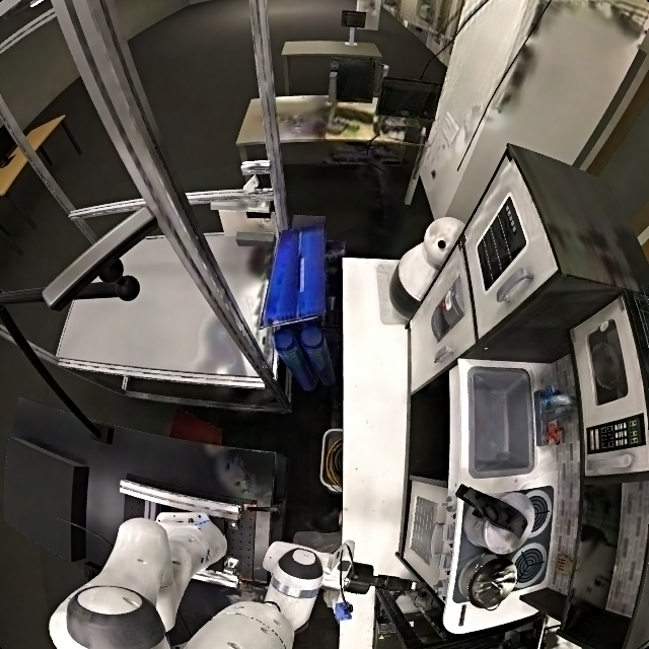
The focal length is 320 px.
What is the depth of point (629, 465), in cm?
27.5
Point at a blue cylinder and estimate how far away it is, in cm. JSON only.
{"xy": [291, 352], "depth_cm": 119.0}
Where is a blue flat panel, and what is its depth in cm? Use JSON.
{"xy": [290, 307], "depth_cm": 114.2}
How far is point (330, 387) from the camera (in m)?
2.005
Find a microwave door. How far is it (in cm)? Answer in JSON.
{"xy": [601, 376], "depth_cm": 38.3}
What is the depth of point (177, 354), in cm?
126.3
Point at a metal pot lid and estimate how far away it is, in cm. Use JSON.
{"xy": [480, 591], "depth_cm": 40.9}
